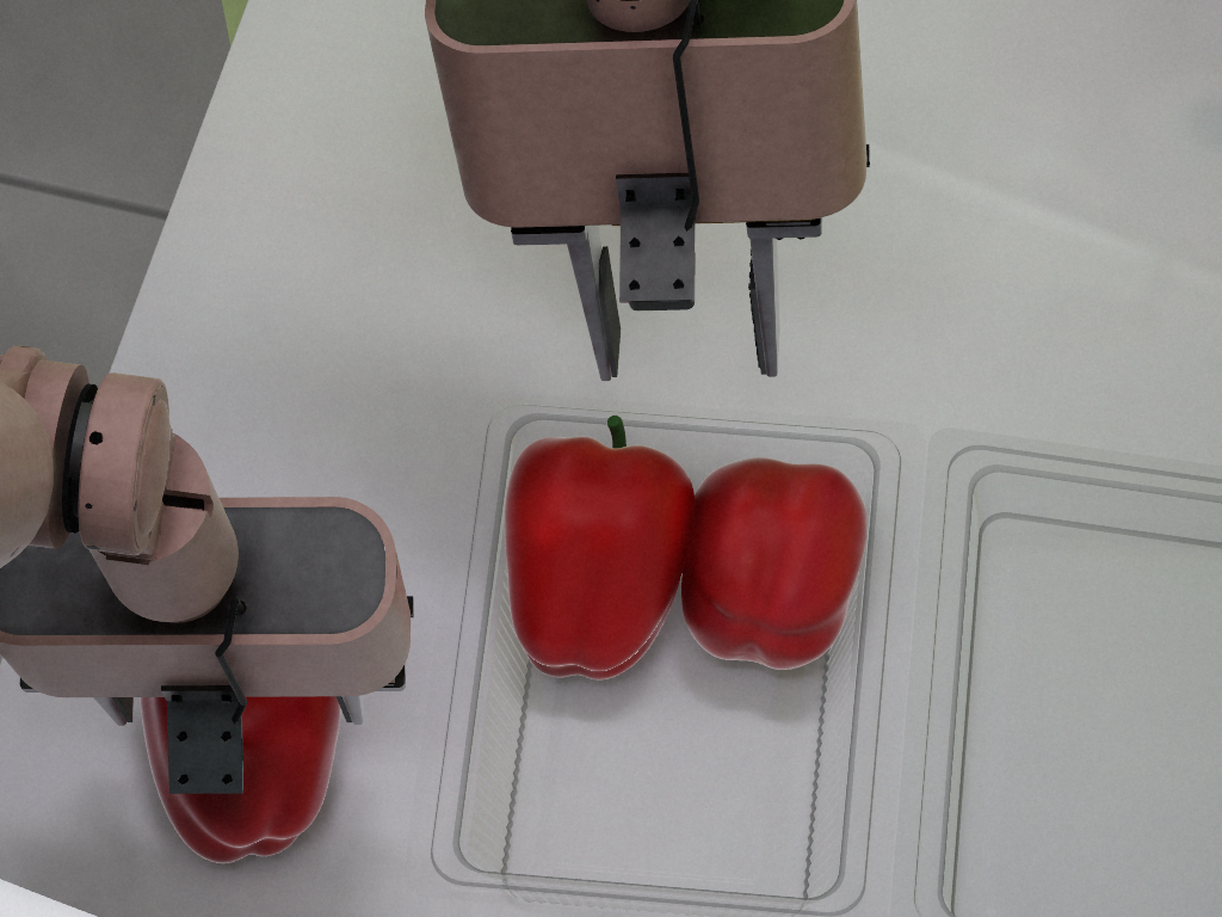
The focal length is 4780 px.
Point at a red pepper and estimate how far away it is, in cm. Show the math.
Pixel: (636, 514)
Edge pixels: (599, 441), (599, 679)
Span in pixels = 679 - 441 = 238 px
Actual span: about 9.8 cm
Depth = focal length * actual span / span in pixels = 4780 * 9.8 / 238 = 196.8 cm
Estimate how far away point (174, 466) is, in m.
1.572
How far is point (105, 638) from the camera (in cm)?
166.5
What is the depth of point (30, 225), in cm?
293.8
